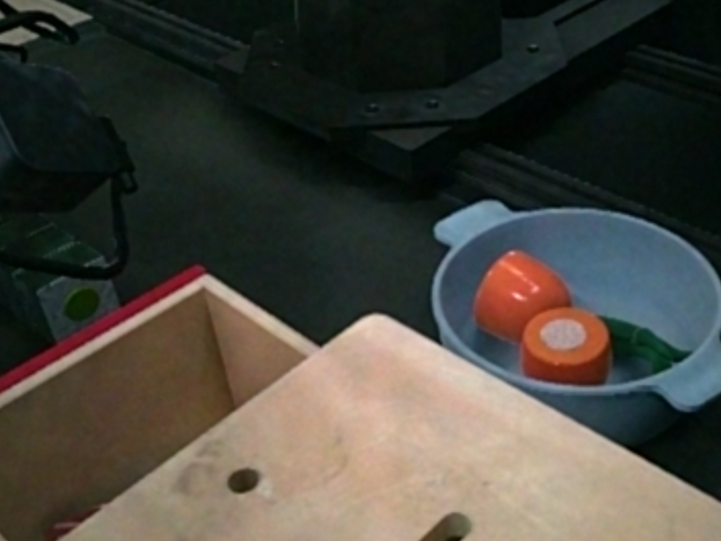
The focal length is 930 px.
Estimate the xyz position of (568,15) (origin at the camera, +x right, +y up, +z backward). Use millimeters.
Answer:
(142, 174, -630)

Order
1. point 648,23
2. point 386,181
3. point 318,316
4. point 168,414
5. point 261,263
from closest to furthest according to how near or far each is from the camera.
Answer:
point 168,414 < point 318,316 < point 261,263 < point 386,181 < point 648,23

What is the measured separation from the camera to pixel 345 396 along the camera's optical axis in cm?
26.9

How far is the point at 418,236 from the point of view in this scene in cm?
51.6

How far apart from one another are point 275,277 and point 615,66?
305 mm

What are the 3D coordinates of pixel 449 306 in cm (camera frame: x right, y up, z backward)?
(4.0, -1.6, -41.9)

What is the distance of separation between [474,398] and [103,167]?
167mm

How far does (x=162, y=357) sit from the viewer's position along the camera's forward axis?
336 millimetres

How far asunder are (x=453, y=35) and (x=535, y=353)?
24.7cm

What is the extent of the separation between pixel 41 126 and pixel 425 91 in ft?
0.91

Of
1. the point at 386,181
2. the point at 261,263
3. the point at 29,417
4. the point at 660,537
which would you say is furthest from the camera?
the point at 386,181

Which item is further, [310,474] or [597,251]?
[597,251]

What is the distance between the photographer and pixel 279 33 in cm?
64.6

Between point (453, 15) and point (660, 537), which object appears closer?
point (660, 537)

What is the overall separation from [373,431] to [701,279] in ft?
0.68

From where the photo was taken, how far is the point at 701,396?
33.4 cm

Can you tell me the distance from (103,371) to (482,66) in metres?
0.34

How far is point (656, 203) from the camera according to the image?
1.709 feet

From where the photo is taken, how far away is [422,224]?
1.722 feet

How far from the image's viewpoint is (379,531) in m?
0.23

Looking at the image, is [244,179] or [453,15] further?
[244,179]

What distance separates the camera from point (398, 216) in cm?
53.3

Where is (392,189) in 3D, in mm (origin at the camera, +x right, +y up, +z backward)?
(19, 48, -556)
